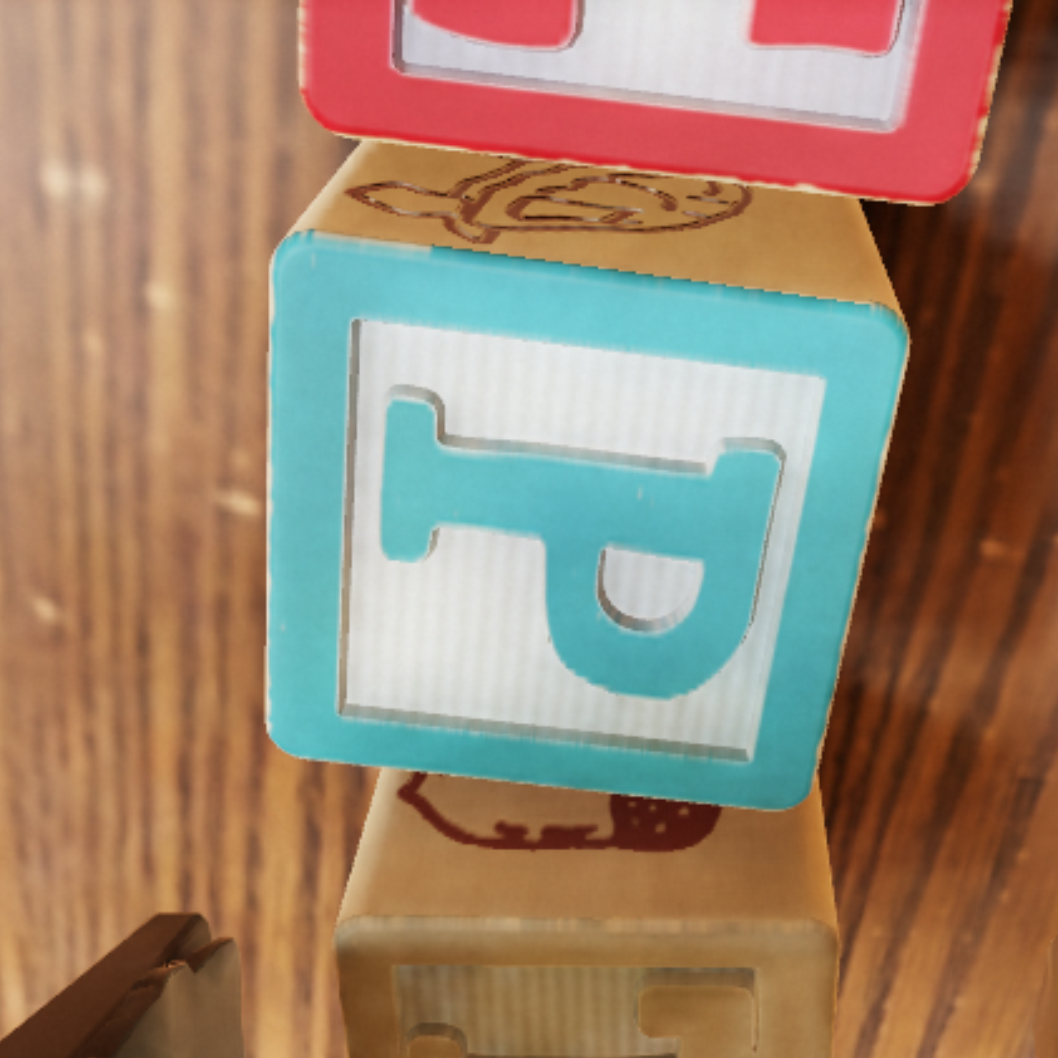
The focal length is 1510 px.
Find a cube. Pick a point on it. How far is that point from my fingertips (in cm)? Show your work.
Where the fingertips would meet: pixel (635, 994), depth: about 9.9 cm
Cube: pixel (559, 491), depth: about 7.4 cm
Forward = object depth - fingertip depth = 7.4 - 9.9 = -2.5 cm
Right of the fingertips: about -0.3 cm
Down from the fingertips: about -3.2 cm
Distance = sqrt(forward^2 + right^2 + down^2) = sqrt((-2.5)^2 + (-0.3)^2 + (-3.2)^2) = 4.1 cm
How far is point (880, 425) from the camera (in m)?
0.072
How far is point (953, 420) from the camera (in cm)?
10.5
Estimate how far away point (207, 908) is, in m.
0.126
